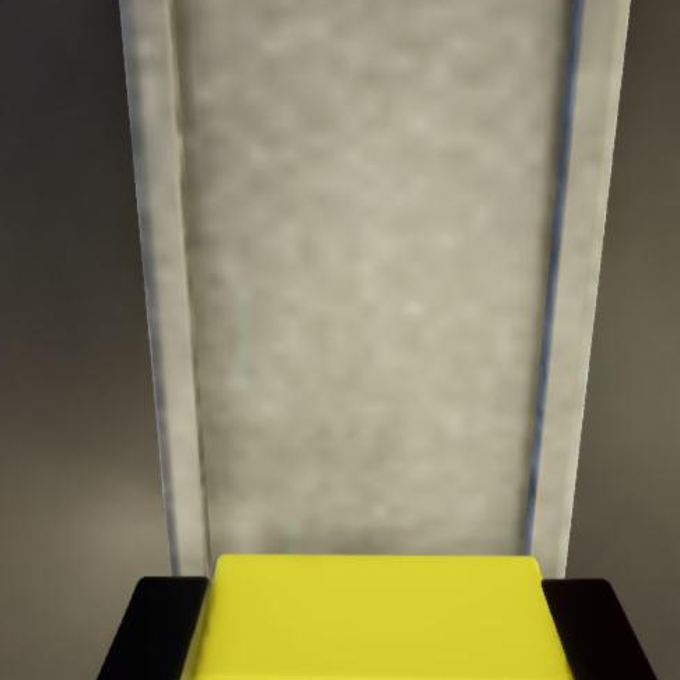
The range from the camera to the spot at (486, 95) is 0.083 m.
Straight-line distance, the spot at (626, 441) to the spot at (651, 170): 0.054 m.
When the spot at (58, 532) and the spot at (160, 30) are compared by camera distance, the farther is the spot at (58, 532).
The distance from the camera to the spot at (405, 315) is 0.092 m.
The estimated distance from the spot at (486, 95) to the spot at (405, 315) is 0.025 m.
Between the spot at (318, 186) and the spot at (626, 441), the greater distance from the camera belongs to the spot at (626, 441).
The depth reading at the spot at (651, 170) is 0.143 m.
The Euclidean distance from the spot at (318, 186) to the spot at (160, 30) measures 0.022 m.
